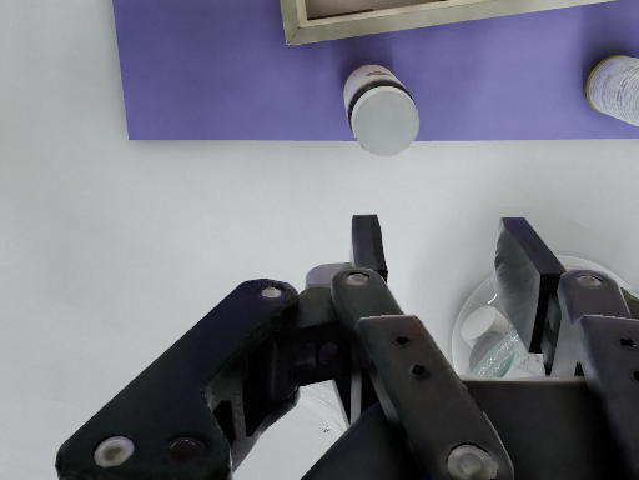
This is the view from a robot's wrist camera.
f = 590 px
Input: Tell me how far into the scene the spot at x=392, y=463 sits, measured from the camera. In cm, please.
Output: 8.2
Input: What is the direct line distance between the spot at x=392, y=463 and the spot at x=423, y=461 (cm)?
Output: 0.8
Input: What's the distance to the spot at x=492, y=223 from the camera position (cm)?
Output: 28.6
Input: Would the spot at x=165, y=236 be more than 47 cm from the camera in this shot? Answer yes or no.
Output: no
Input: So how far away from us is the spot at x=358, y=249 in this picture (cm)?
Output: 14.8
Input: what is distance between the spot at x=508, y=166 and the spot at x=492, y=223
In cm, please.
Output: 2.8
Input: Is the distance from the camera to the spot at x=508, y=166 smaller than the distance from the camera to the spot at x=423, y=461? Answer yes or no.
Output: no
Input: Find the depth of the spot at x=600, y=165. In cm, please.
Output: 27.5
